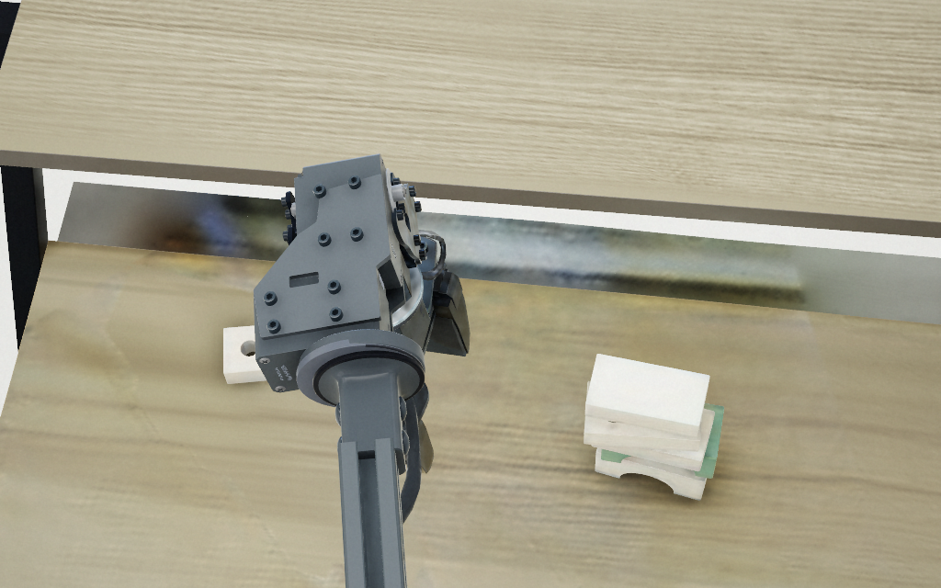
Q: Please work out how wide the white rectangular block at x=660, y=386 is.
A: 3.2 cm.
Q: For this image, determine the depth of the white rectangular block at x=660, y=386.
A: 89.1 cm.
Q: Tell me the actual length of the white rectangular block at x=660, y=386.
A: 5.8 cm.
